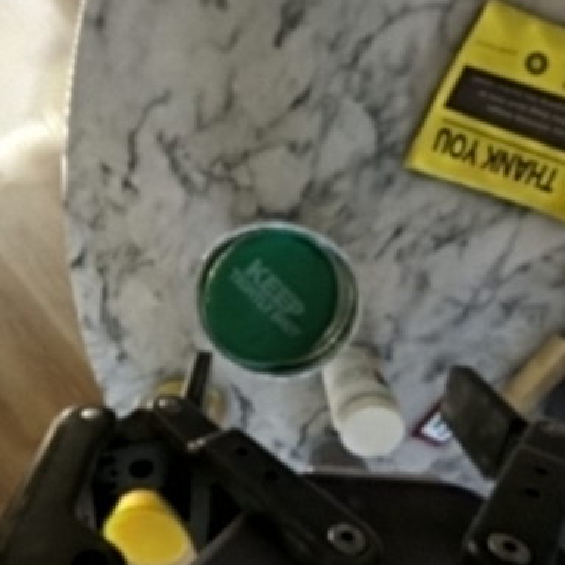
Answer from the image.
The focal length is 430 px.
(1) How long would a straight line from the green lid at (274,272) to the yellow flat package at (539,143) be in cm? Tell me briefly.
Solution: I'd say 21.4 centimeters.
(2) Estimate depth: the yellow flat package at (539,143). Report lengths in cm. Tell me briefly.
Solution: Estimated at 33.3 centimeters.
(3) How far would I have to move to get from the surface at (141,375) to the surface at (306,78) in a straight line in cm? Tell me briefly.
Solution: I'd say 28.3 centimeters.
